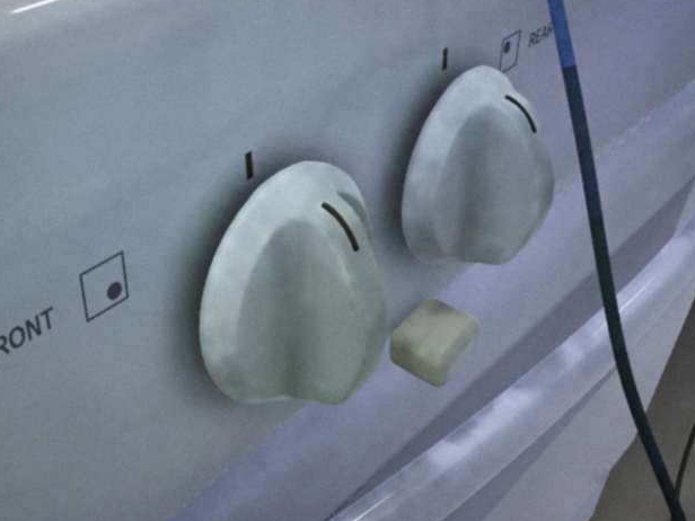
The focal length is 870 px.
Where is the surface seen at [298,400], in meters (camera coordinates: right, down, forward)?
(-0.013, 0.038, 0.233)

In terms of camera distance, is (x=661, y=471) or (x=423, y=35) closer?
(x=423, y=35)

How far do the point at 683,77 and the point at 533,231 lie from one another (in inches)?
8.05

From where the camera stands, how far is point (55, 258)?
0.495 feet

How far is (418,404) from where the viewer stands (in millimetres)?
349

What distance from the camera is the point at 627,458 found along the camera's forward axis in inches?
50.02

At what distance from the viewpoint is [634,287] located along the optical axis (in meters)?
0.349

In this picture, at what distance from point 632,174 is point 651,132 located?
0.072 ft

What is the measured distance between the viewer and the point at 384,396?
0.317 meters

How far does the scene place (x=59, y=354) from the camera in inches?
6.28

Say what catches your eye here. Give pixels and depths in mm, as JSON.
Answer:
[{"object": "stove knob", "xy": [457, 210], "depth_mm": 236}]

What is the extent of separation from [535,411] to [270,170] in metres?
0.155

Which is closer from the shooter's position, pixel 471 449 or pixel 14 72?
pixel 14 72

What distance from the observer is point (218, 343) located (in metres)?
0.178

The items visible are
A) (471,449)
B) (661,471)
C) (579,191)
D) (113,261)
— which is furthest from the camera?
(579,191)

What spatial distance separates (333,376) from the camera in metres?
0.193

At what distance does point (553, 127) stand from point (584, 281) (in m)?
0.178

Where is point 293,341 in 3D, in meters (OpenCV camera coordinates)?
(-0.012, 0.018, 0.192)
